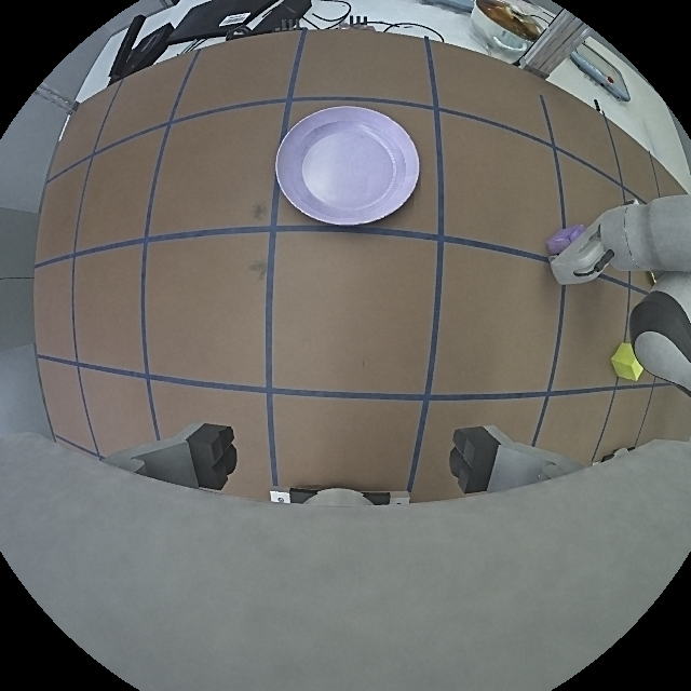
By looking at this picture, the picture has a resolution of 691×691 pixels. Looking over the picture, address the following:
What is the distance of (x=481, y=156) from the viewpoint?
1.135 ft

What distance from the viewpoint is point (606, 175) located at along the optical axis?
1.093 ft

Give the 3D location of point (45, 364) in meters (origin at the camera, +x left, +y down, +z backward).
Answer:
(0.779, 0.049, -0.413)

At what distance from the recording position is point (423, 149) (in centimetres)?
34.8

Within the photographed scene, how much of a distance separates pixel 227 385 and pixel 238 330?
0.303 ft

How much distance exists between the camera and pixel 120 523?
0.026 meters

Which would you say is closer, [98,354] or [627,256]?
[627,256]

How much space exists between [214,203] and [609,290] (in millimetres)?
762

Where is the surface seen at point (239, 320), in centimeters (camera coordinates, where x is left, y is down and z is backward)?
(16.0, -3.8, -39.6)

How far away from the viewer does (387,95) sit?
1.077 ft

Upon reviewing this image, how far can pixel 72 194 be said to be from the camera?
13.53 inches

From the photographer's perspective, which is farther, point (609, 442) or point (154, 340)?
point (609, 442)

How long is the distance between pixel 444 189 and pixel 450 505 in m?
0.438

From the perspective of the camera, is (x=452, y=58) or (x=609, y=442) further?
(x=609, y=442)

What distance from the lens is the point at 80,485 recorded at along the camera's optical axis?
3.0 centimetres

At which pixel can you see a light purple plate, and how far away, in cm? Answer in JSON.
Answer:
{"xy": [311, 170], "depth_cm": 35.2}

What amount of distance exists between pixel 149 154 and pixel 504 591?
0.635m

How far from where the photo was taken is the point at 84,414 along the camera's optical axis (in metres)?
0.433
